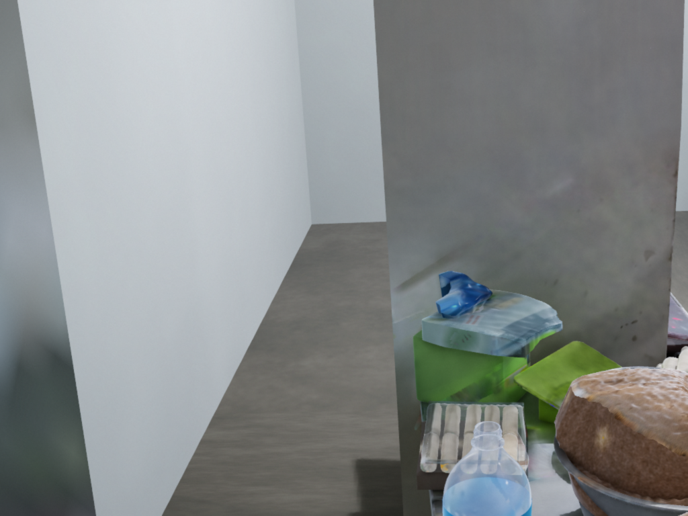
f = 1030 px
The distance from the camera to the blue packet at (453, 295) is five feet.
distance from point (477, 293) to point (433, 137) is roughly one foot
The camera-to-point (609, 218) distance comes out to six feet.
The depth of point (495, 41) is six feet.
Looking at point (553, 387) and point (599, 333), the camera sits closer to point (553, 387).
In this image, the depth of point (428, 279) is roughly six feet.
